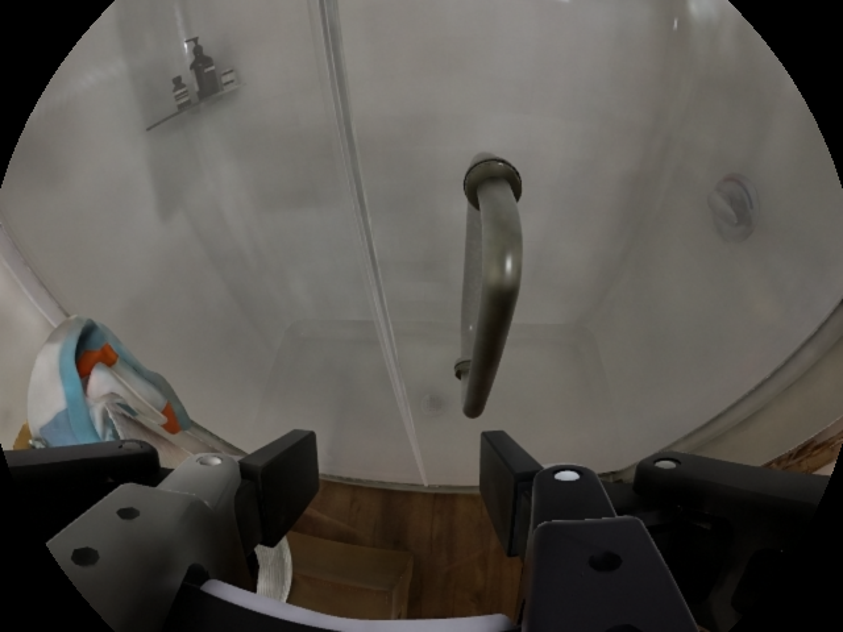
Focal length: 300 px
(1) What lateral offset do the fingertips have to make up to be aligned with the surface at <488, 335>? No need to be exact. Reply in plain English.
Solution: 4cm to the right or so.
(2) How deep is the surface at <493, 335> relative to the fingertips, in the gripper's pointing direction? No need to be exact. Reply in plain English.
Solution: 6cm or so.
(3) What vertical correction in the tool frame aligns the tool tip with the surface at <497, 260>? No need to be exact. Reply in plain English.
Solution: It's 8cm up.
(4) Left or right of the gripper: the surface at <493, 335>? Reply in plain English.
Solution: Easy: right.
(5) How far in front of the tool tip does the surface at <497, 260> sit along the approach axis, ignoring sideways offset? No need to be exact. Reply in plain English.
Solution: Approx. 3cm.
